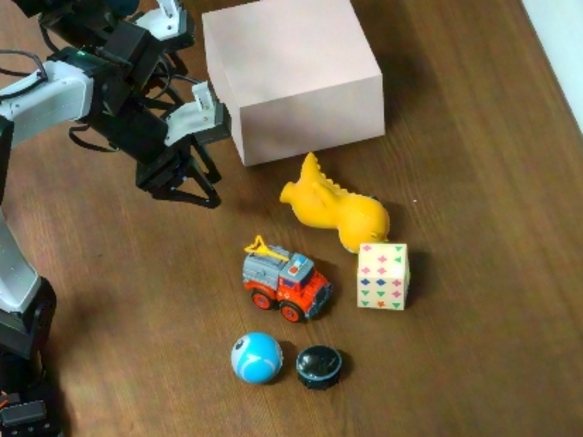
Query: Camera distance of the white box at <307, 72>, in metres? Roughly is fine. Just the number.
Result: 4.7
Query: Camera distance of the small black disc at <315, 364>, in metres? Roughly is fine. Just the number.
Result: 4.4
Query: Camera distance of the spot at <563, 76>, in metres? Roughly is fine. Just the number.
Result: 4.8
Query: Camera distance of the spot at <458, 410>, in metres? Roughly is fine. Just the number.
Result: 4.4
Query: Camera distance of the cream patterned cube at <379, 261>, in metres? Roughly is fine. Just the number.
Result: 4.5
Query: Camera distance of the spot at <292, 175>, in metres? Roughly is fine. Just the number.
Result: 4.7
